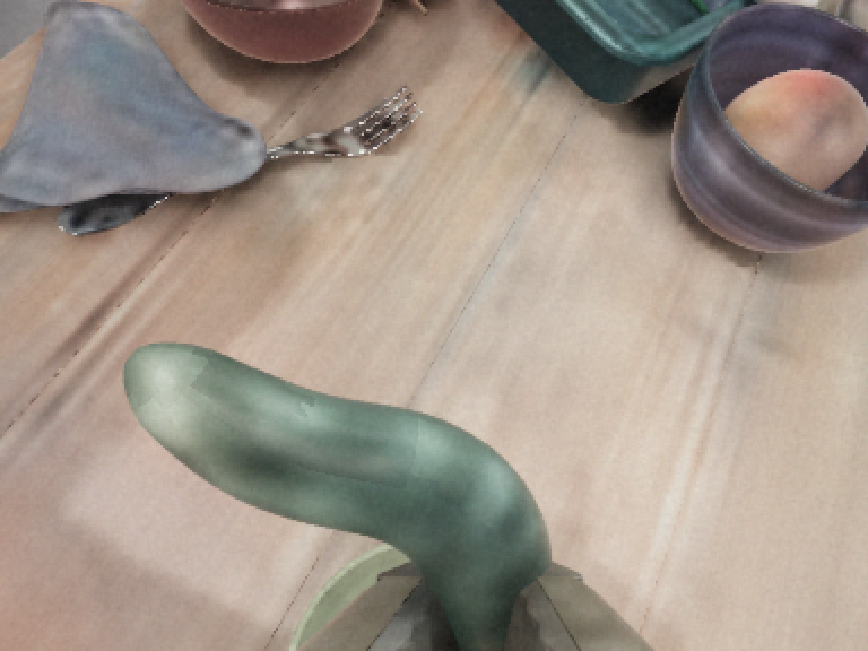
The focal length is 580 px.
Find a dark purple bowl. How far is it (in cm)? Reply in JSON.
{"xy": [738, 55], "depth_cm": 34.5}
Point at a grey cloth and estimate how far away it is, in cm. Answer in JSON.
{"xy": [105, 68], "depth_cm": 31.5}
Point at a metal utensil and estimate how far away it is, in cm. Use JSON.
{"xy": [324, 143], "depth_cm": 33.2}
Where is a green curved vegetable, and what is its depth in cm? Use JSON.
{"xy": [423, 500], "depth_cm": 6.8}
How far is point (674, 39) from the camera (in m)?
0.329
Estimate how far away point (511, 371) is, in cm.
30.8
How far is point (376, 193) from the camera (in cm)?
33.4
